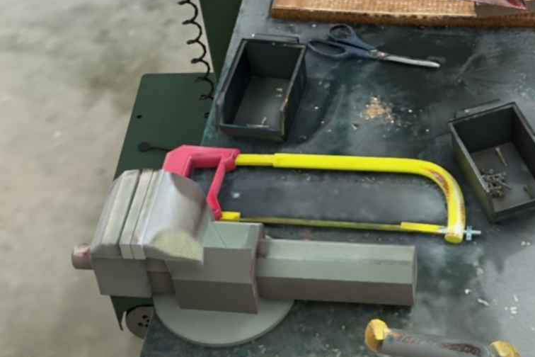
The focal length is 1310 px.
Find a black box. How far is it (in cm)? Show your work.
Pixel: (276, 56)
Edge pixels: (226, 74), (301, 100)
Apparent size = √((301 − 226)² + (100 − 74)²) = 79 px
Physical size ≈ 12.1 cm
Distance from the camera = focal length × physical size ÷ apparent size = 1310 × 12.1 ÷ 79 = 200.6 cm
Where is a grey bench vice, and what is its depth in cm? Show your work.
Pixel: (202, 310)
Edge pixels: (173, 172), (242, 343)
Apparent size = √((242 − 173)² + (343 − 172)²) = 184 px
Physical size ≈ 23.1 cm
Distance from the camera = focal length × physical size ÷ apparent size = 1310 × 23.1 ÷ 184 = 164.5 cm
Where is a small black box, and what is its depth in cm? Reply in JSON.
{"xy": [519, 142], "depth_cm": 183.6}
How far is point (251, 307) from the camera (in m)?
1.646
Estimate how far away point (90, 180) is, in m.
3.284
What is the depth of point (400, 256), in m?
1.619
